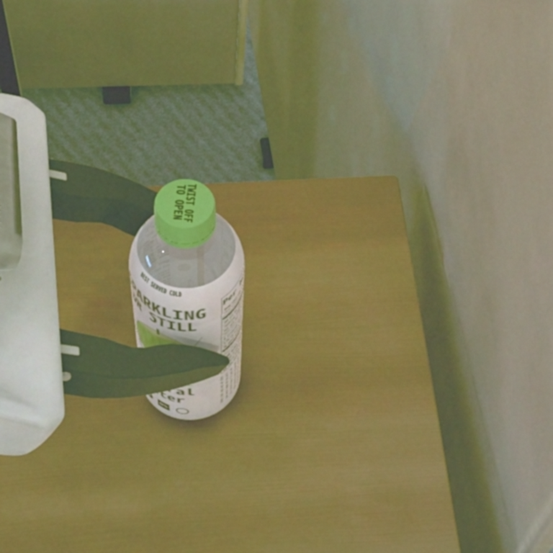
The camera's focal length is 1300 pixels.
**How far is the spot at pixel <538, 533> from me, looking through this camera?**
about 71.7 cm

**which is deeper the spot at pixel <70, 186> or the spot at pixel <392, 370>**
the spot at pixel <392, 370>

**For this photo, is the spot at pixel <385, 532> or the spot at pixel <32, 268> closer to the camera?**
the spot at pixel <32, 268>

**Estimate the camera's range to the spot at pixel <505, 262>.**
about 72.6 cm

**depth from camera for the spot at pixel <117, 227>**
about 73.2 cm

